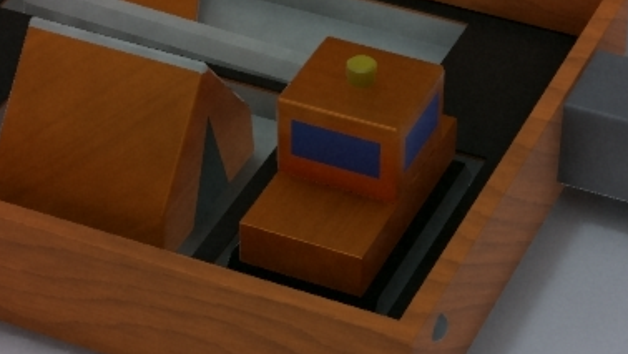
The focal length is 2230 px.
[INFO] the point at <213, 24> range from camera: 14.2 inches.
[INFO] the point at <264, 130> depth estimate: 13.3 inches.
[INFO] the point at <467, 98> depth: 13.2 inches.
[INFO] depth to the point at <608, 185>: 12.7 inches.
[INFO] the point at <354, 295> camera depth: 11.6 inches.
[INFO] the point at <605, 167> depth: 12.7 inches.
